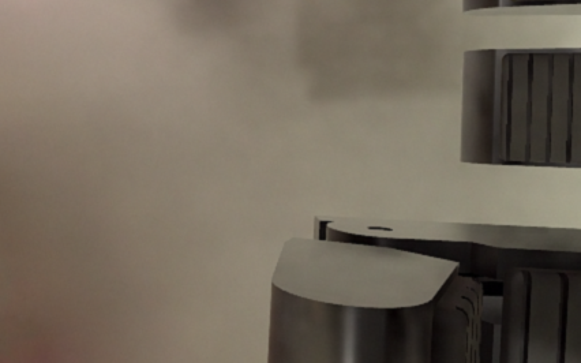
[request] How far off is the spot at pixel (454, 350) from whoever took this picture, in cm?
[reply] About 5.3 cm.
[request] I need the actual distance from the spot at pixel (478, 56) to the spot at pixel (536, 351), not the on-screen one. Report lengths in cm.
[reply] That's roughly 7.6 cm.
[request] Could you check if the spot at pixel (536, 55) is closer to the camera than 7 cm? (Y/N)
[reply] N.
[request] How far is the spot at pixel (298, 242) away from the spot at pixel (568, 356), in cm?
[reply] My estimate is 2.9 cm.
[request] From the camera, how far is the spot at pixel (478, 56), in cm?
[reply] Close to 13.3 cm.
[request] Give the range difference of the spot at pixel (502, 148) relative to the spot at pixel (568, 356). Report lengths in cm.
[reply] 5.9 cm, approximately.
[request] Estimate the camera's range to the spot at pixel (536, 351). Report lengths in cm.
[reply] 7.1 cm, roughly.
